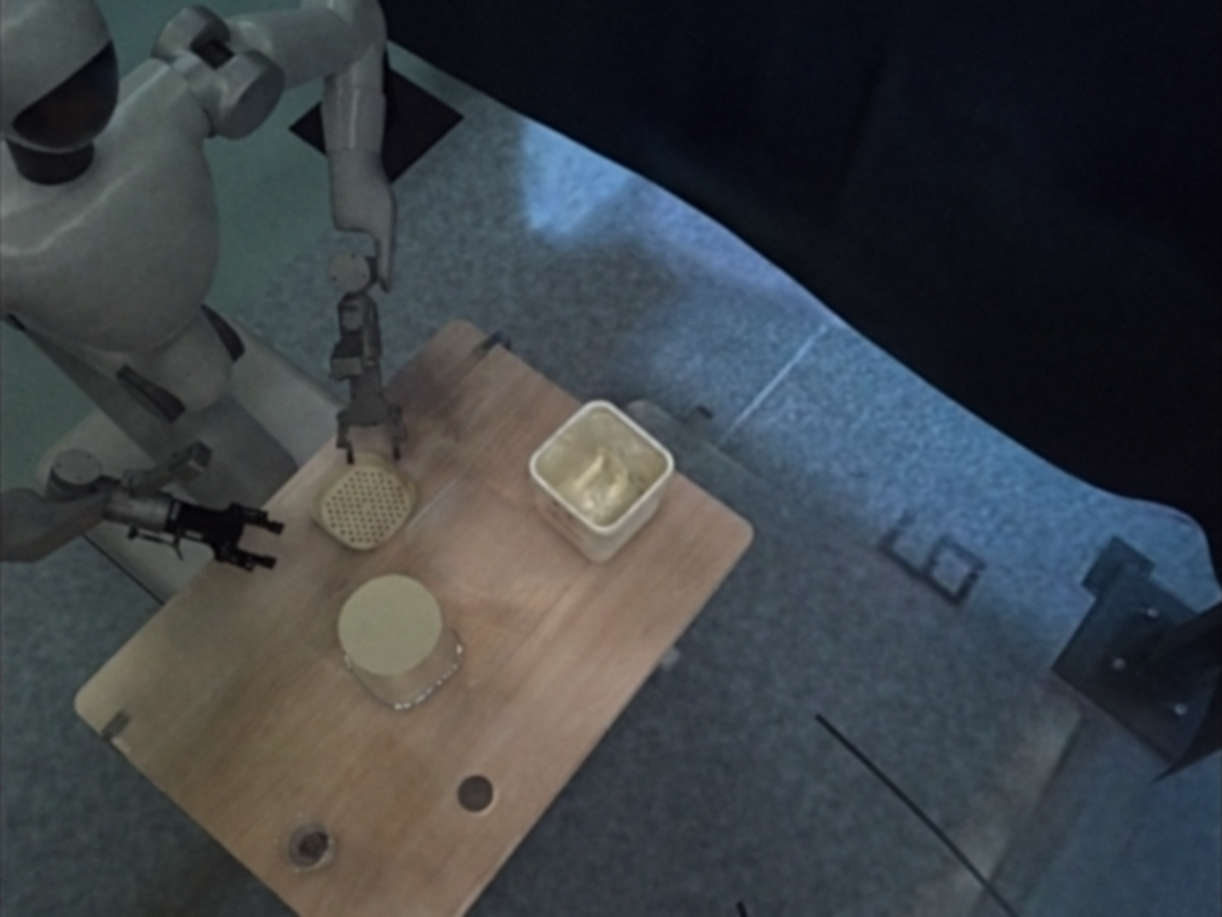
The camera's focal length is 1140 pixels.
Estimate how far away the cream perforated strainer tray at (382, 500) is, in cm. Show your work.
Physical span ≈ 13.6 cm
Opposite edges: (331, 534), (397, 468)
Span in the image = sqrt((397 - 331)^2 + (534 - 468)^2) = 93 px
Distance = focal length * physical span / span in the image = 1140 * 13.6 / 93 = 166.7 cm
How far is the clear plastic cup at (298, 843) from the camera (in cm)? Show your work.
Physical span ≈ 7.1 cm
Opposite edges: (273, 852), (330, 833)
Span in the image = sqrt((330 - 273)^2 + (852 - 833)^2) = 60 px
Distance = focal length * physical span / span in the image = 1140 * 7.1 / 60 = 134.9 cm
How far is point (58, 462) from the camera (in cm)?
144.0
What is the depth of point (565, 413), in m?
1.759
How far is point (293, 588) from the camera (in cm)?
162.4
